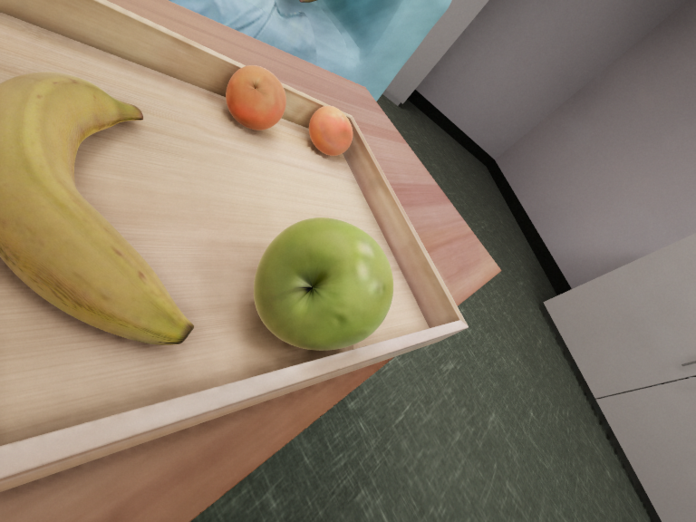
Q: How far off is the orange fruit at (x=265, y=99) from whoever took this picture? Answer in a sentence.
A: The distance between the lens and the orange fruit at (x=265, y=99) is 27.1 centimetres.
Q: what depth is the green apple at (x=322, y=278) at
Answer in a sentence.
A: The camera depth at the green apple at (x=322, y=278) is 15.3 centimetres.
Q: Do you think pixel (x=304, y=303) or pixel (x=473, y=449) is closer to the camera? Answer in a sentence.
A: Out of pixel (x=304, y=303) and pixel (x=473, y=449), closest to the camera is pixel (x=304, y=303).
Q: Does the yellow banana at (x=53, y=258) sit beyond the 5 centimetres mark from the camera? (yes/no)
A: yes
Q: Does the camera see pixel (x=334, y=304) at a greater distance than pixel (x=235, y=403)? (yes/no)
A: yes
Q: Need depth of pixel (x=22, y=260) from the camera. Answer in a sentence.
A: The z-distance from the camera to pixel (x=22, y=260) is 11.7 centimetres.
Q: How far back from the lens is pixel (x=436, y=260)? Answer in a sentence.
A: The z-distance from the camera to pixel (x=436, y=260) is 39.3 centimetres.
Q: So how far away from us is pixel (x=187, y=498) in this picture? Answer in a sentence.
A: Relative to the camera, pixel (x=187, y=498) sits at a depth of 12.9 centimetres.
